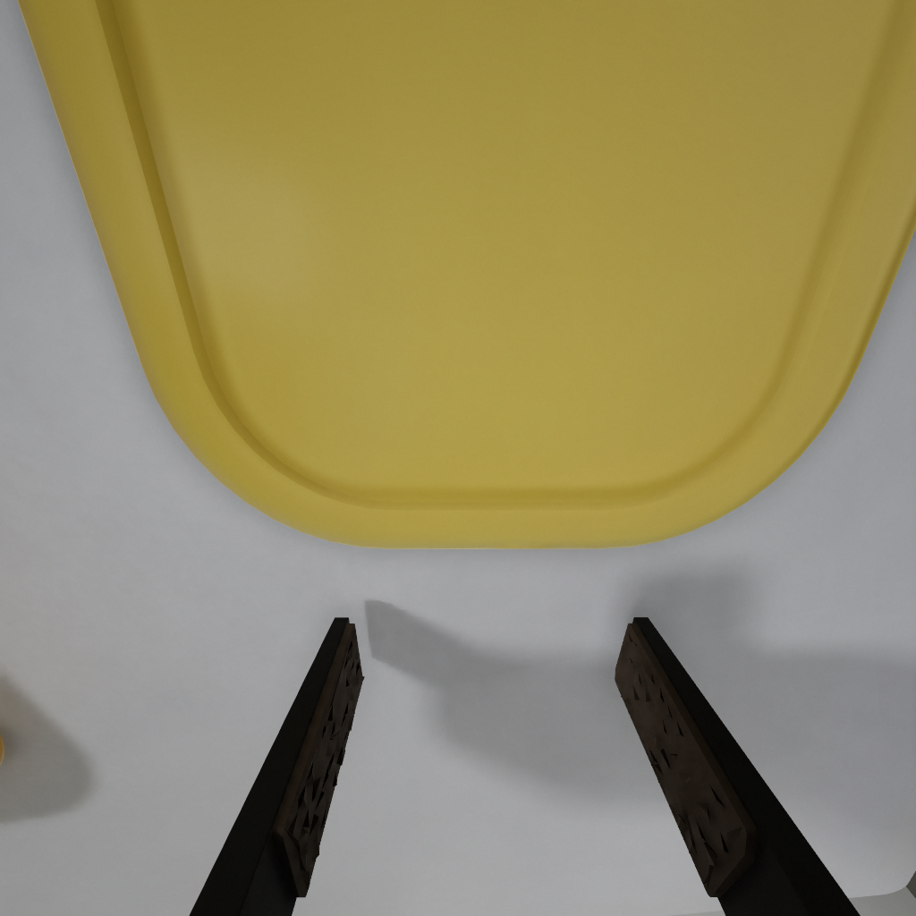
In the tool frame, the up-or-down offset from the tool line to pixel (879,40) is 14 centimeters up.
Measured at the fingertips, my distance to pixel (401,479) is 6 centimeters.
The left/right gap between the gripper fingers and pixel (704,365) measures 5 centimeters right.
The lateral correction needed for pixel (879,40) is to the right.
